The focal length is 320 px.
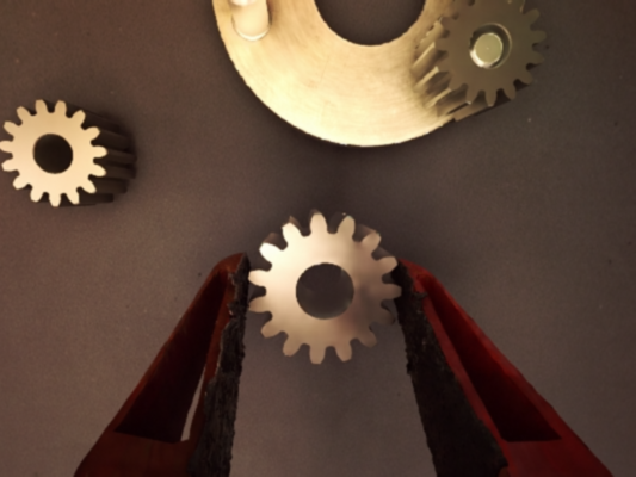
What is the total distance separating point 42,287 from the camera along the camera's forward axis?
157 millimetres

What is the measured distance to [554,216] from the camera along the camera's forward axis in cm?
16.9

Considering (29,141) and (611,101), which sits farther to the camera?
(611,101)

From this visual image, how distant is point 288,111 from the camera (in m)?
0.146

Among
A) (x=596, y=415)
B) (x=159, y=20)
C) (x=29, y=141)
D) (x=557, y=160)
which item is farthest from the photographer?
(x=596, y=415)

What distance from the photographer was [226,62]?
0.149m

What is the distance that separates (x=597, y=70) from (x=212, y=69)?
0.183 meters

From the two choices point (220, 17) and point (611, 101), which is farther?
point (611, 101)

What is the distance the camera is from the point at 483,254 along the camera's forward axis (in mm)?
169

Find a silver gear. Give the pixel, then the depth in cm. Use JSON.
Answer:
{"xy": [298, 303], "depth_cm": 8.8}

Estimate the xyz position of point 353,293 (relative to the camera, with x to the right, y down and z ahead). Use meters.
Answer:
(0.010, 0.015, 0.088)

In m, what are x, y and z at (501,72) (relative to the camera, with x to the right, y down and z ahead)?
(0.068, -0.062, 0.123)

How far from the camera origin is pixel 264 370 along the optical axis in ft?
0.557

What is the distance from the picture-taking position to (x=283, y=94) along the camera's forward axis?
0.474 feet

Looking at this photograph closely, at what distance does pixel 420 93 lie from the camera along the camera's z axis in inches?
5.85

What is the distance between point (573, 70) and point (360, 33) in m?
0.103

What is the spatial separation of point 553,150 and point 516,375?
148 mm

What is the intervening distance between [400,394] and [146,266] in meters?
0.148
